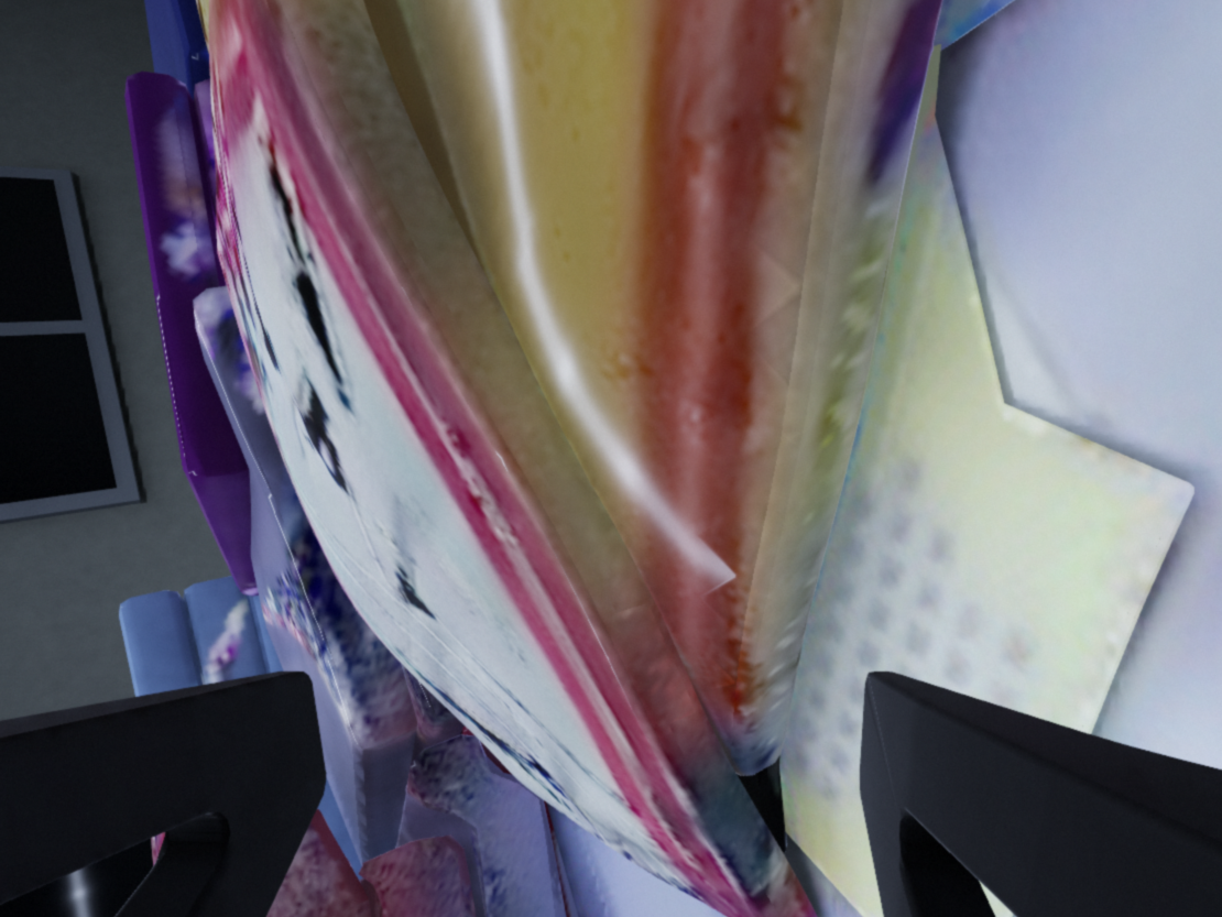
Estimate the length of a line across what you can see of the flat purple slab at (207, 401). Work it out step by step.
True size: about 43.5 cm
Opposite edges: (156, 72), (237, 586)
Apparent size = sqrt((237 - 156)^2 + (586 - 72)^2) = 520 px
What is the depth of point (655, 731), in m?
0.206
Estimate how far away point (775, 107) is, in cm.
13.7
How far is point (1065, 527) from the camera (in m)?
0.151
